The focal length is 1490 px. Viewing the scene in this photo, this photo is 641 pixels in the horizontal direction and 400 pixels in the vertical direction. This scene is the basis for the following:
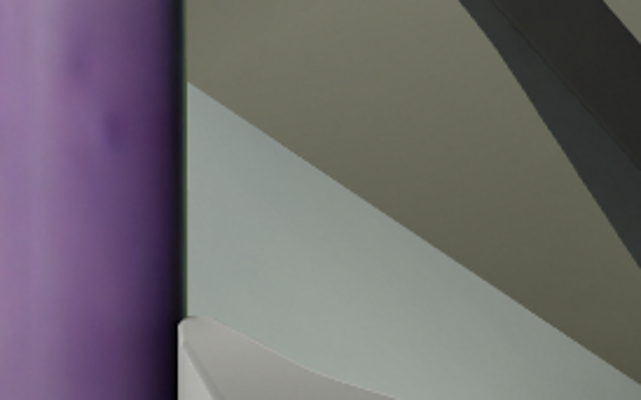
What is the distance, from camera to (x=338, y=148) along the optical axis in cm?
59.8

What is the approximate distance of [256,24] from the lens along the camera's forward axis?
1.814 ft

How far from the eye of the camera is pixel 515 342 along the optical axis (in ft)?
1.817

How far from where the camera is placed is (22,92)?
4.15 inches

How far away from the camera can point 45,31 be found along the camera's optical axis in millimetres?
105

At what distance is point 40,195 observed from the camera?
4.12 inches

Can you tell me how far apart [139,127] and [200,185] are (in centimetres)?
34.3

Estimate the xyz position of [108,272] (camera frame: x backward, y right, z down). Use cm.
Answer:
(-10.5, -1.5, 0.5)

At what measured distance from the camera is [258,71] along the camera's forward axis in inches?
22.33

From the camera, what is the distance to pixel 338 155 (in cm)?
60.0

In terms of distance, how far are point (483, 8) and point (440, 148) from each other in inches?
17.73

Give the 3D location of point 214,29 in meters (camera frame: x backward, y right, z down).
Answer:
(-0.551, -0.039, -0.063)

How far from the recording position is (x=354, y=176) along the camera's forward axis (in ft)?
1.997

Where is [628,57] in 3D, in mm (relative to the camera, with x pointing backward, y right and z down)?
(-160, 32, -15)
